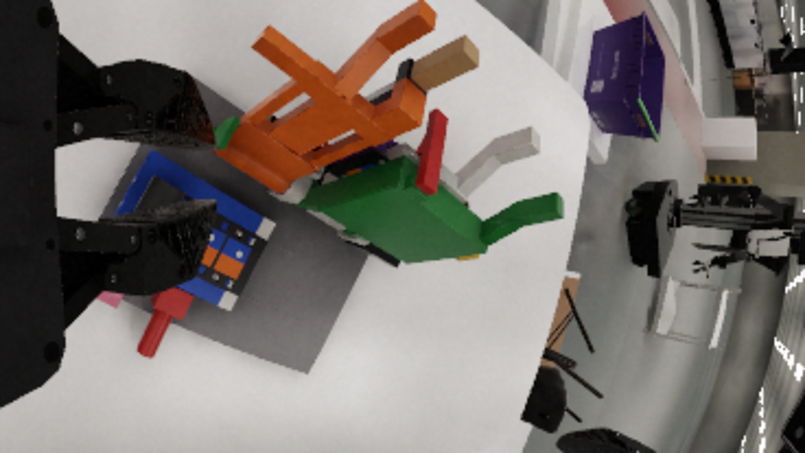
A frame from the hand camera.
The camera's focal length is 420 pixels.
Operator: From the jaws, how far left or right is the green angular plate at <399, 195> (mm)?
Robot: 93 millimetres right.
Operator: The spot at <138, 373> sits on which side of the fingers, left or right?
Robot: Left.
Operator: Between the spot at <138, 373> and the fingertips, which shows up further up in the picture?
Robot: The fingertips.
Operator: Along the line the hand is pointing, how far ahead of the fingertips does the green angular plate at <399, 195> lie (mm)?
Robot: Approx. 53 millimetres.
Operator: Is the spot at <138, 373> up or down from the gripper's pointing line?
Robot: Down.
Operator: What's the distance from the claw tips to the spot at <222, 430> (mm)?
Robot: Approx. 268 millimetres.
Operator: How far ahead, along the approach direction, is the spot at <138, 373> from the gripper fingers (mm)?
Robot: Approx. 73 millimetres.
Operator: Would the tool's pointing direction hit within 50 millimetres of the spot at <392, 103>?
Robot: No.
